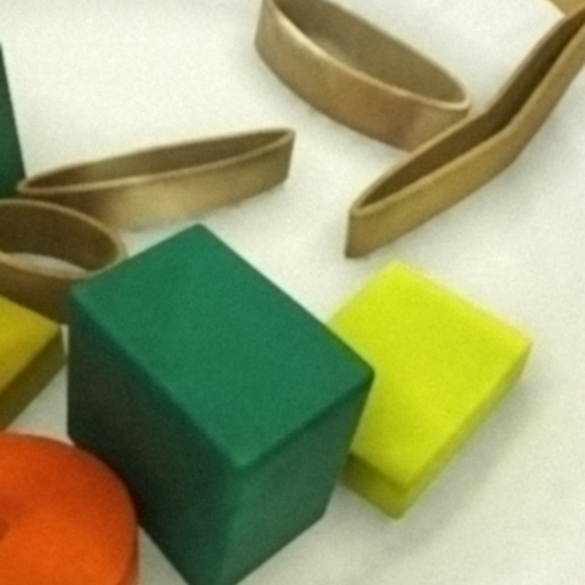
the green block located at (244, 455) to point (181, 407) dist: 0.010 metres
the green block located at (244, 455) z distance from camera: 0.113 metres
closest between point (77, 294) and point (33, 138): point (77, 294)
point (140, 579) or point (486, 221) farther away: point (486, 221)
